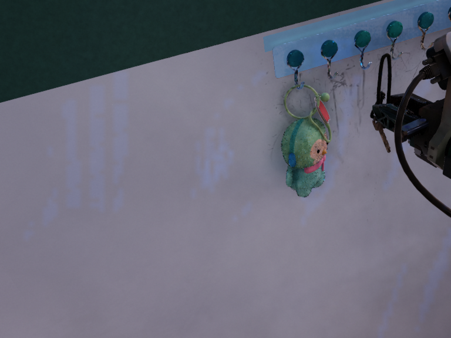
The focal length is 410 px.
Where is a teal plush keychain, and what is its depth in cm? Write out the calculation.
Position in the image: (295, 147)
Edges: (282, 139), (329, 142)
Size in pixels = sqrt((329 - 282)^2 + (142 - 139)^2) = 47 px
Physical size: about 5.9 cm
Distance from the camera = focal length * physical size / size in pixels = 410 * 5.9 / 47 = 51.5 cm
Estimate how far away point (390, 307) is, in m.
0.84
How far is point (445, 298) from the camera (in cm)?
88.8
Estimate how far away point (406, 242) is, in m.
0.74
